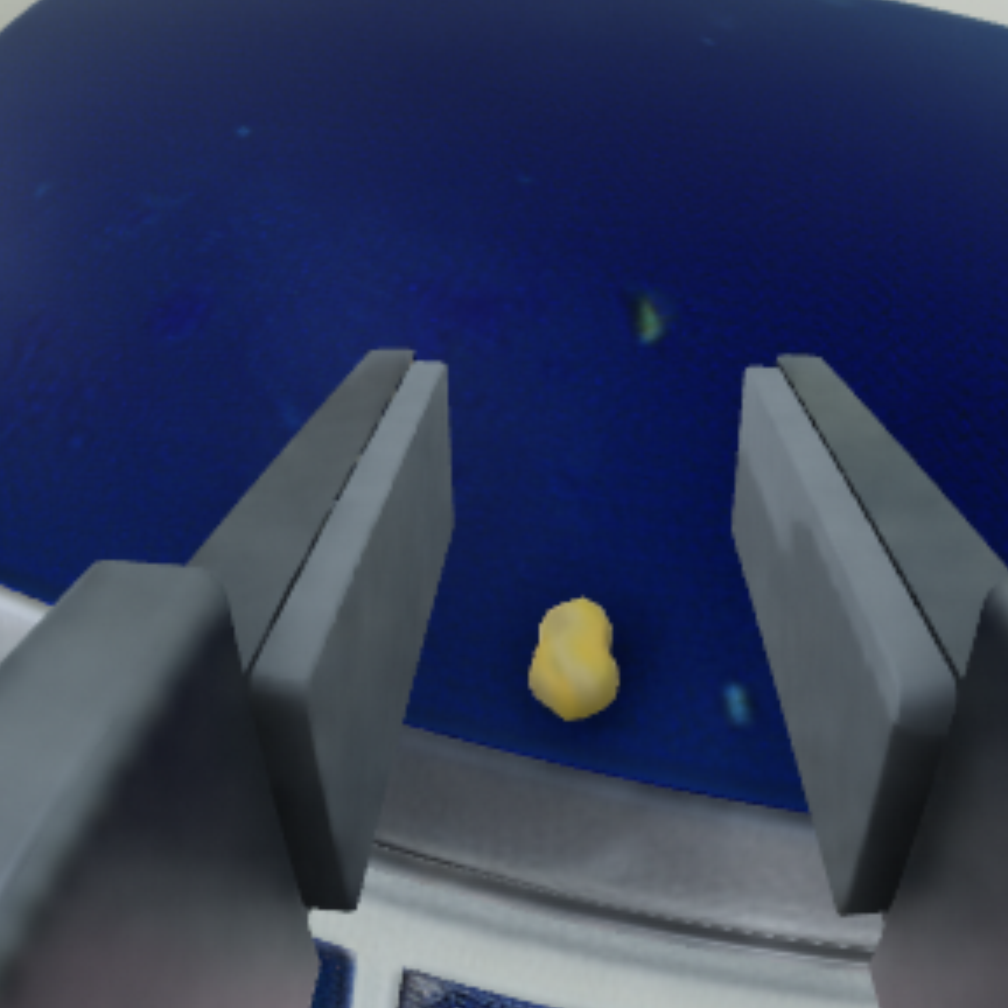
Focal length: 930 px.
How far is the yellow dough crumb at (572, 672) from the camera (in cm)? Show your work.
True span: about 1.4 cm
Edges: (563, 605), (579, 717)
Span in the image = sqrt((579 - 563)^2 + (717 - 605)^2) = 113 px
Distance = focal length * true span / span in the image = 930 * 1.4 / 113 = 11.5 cm
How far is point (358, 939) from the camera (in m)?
0.12
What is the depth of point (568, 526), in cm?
12.6
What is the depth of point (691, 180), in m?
0.17
